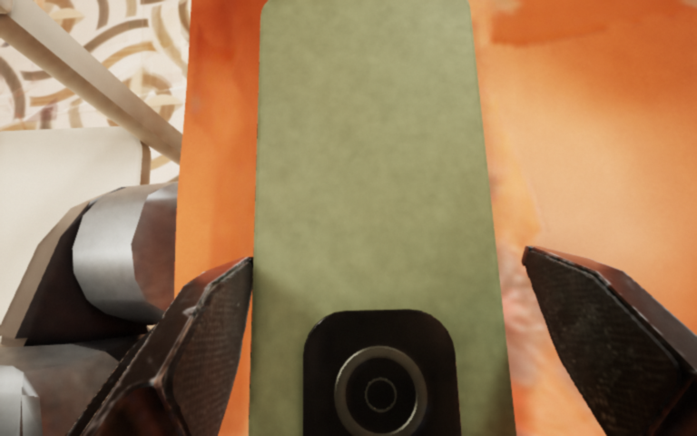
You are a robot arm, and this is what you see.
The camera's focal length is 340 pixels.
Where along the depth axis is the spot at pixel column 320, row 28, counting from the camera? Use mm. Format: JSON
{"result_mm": 114}
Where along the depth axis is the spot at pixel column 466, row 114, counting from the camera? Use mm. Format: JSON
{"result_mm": 107}
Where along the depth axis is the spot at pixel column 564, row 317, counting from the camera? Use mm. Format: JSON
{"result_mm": 84}
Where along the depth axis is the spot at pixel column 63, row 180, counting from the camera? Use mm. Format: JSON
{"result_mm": 453}
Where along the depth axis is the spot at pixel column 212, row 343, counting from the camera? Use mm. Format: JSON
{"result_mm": 72}
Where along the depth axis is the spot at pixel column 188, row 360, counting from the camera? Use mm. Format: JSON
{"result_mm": 61}
